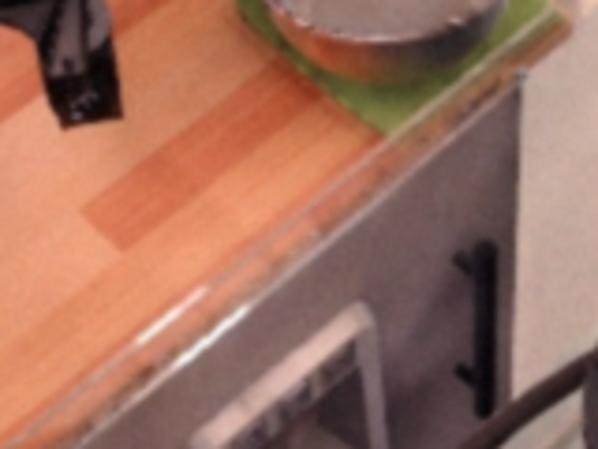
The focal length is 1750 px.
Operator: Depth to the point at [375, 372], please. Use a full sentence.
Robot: The distance between the lens and the point at [375, 372] is 88.6 centimeters.
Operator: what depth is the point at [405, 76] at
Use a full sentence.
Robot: From the lens, the point at [405, 76] is about 73.4 centimeters away.
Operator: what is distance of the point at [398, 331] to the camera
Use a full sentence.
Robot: The photo places the point at [398, 331] at a depth of 90.3 centimeters.
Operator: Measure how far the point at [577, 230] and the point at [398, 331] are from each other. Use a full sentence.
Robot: The distance of the point at [577, 230] from the point at [398, 331] is about 19.3 centimeters.
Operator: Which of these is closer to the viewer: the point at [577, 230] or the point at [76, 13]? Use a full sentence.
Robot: The point at [577, 230] and the point at [76, 13] differ in depth, and the closer of them is the point at [76, 13].
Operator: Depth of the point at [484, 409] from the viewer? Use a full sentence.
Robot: The z-distance from the camera to the point at [484, 409] is 99.2 centimeters.
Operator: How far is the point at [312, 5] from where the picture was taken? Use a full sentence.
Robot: Along the camera's viewing axis, the point at [312, 5] is 77.9 centimeters out.
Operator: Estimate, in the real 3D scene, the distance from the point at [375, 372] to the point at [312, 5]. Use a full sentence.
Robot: The direct distance between the point at [375, 372] and the point at [312, 5] works out to 20.5 centimeters.
